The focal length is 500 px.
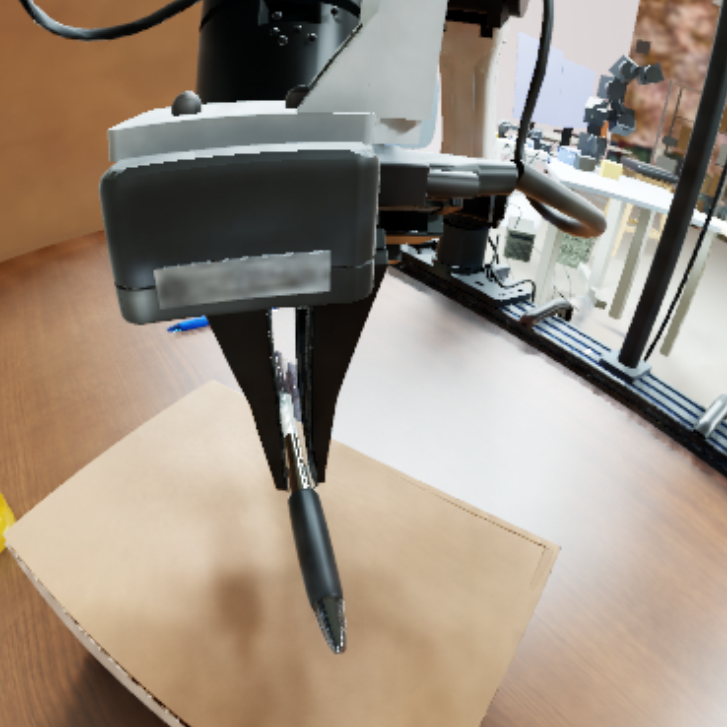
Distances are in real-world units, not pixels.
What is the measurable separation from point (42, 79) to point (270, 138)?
880 millimetres

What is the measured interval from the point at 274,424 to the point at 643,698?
25.2 cm

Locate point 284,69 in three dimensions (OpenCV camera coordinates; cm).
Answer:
(-2.3, -8.4, 12.6)

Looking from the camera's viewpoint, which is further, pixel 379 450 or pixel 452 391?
pixel 452 391

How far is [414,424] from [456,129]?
0.293m

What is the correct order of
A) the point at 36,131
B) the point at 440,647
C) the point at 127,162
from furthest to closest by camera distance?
the point at 36,131, the point at 440,647, the point at 127,162

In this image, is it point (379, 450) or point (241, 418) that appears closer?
point (241, 418)

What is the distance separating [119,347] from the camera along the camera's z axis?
0.488 meters

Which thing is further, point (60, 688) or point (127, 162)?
point (60, 688)

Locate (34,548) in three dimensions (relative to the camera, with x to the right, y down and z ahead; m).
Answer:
(-0.136, 0.068, 0.164)

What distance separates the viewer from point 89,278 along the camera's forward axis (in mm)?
646

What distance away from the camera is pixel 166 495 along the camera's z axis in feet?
0.637

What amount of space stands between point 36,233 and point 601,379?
2.997 ft

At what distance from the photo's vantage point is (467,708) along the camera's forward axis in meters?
0.125

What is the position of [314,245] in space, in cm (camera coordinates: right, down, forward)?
(-0.7, -1.7, 7.2)

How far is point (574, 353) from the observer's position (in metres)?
0.487

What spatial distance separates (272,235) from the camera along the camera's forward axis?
70mm

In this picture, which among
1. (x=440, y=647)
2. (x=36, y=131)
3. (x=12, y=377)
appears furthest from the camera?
(x=36, y=131)

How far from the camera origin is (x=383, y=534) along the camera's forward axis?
0.605 feet

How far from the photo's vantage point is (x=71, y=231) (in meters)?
0.806

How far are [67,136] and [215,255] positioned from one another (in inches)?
35.14

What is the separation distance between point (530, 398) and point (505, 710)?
0.293 meters

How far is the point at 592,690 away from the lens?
0.696 ft
